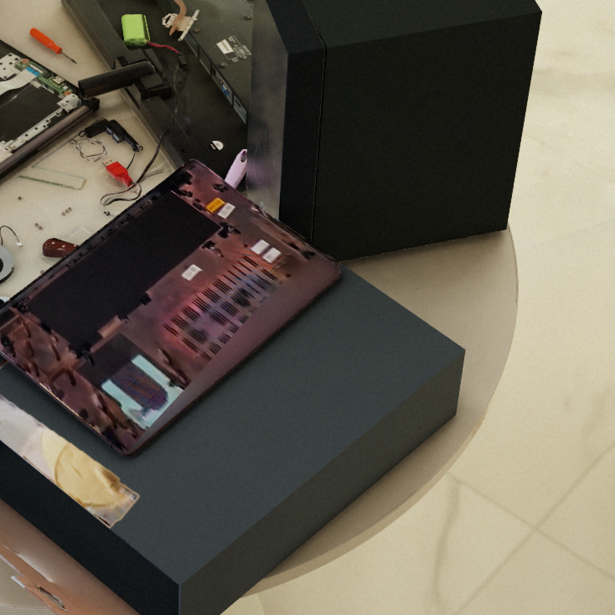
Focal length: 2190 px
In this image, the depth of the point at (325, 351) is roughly 240 cm.
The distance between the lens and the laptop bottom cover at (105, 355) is 236 cm.
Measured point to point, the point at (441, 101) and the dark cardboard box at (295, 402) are 40 cm apart.
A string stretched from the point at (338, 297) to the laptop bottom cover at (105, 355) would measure 28 cm.
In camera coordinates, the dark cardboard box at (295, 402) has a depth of 234 cm.
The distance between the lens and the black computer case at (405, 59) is 242 cm.
